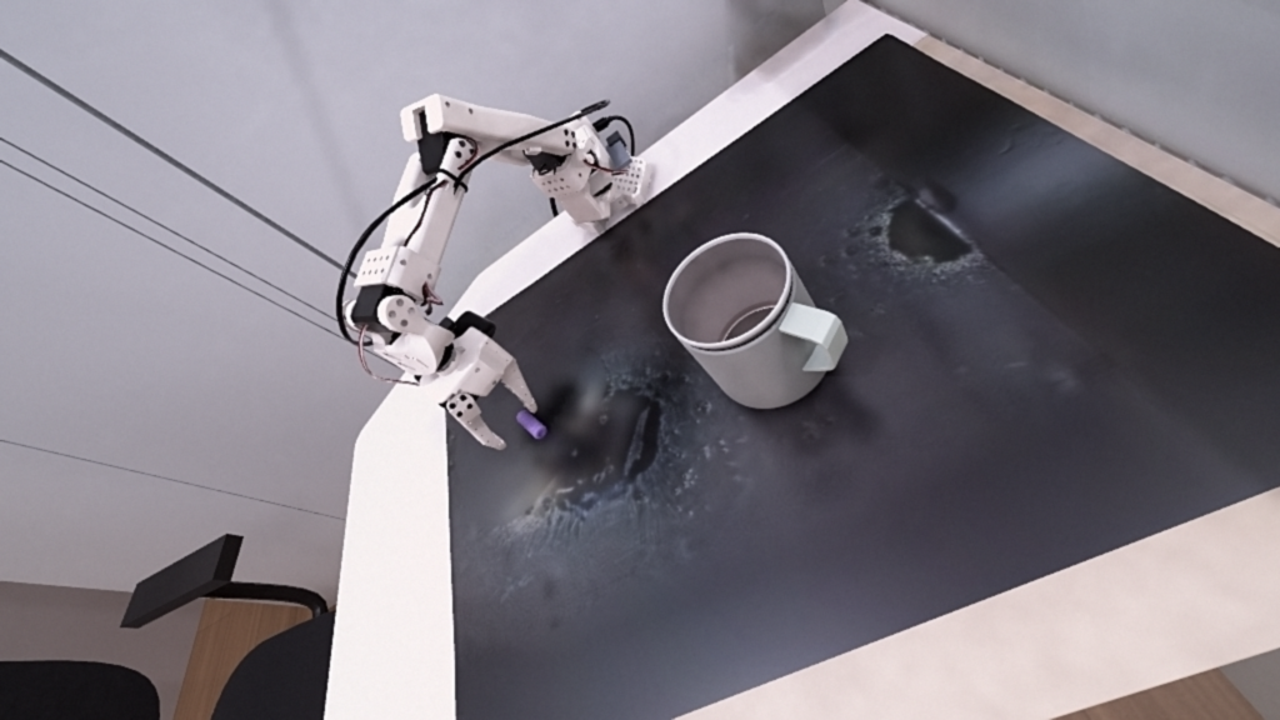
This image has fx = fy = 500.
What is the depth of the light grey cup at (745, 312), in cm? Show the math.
Real size ≈ 12.8 cm
Endpoints: (694, 251), (810, 391)
Size in pixels = √((810 - 694)² + (391 - 251)²) = 182 px
Distance = focal length · real size / size in pixels = 500 · 12.8 / 182 = 35.2 cm
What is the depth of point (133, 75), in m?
0.50
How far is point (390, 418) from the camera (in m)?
0.62
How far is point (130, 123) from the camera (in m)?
0.53
